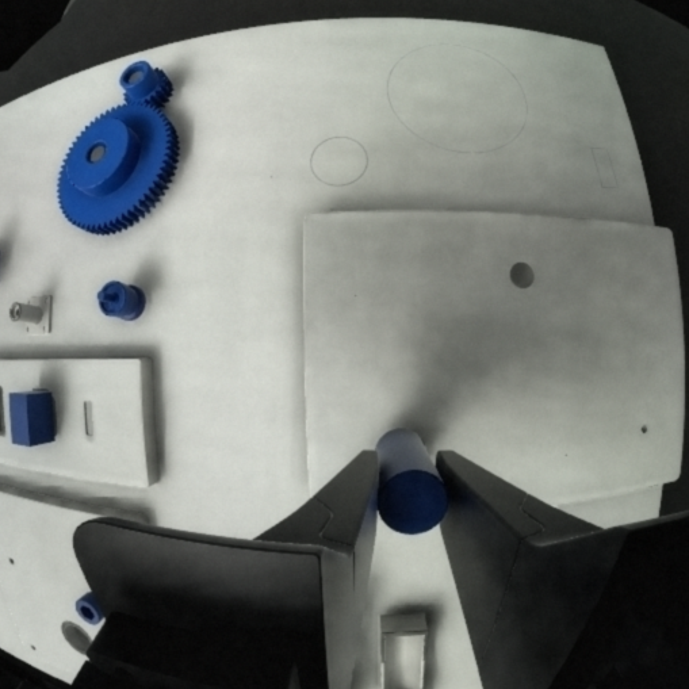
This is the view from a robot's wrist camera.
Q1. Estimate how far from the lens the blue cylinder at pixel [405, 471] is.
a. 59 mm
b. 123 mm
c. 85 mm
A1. c

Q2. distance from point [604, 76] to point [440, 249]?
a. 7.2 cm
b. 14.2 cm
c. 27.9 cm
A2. b

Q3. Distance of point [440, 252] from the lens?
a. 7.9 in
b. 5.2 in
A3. b

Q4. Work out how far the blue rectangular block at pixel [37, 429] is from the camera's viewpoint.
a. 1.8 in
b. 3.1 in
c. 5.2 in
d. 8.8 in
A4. c

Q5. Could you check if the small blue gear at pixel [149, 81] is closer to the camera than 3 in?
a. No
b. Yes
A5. a

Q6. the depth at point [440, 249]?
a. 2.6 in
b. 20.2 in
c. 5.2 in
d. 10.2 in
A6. c

